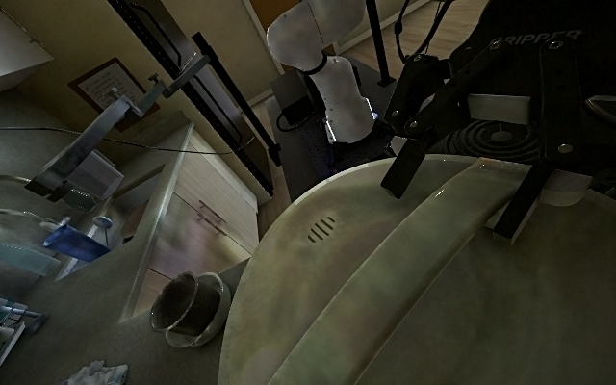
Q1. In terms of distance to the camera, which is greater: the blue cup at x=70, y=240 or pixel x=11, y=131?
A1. pixel x=11, y=131

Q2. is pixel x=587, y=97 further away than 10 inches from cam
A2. no

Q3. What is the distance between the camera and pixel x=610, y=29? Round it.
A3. 4 inches

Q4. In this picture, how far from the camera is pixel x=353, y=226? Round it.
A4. 7 inches

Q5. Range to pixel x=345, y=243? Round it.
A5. 7 inches

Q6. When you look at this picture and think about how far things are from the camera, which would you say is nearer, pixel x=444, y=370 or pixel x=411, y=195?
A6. pixel x=444, y=370

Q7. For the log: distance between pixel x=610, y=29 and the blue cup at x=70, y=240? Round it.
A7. 49 inches

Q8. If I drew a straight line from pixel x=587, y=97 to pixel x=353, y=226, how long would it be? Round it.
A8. 6 inches

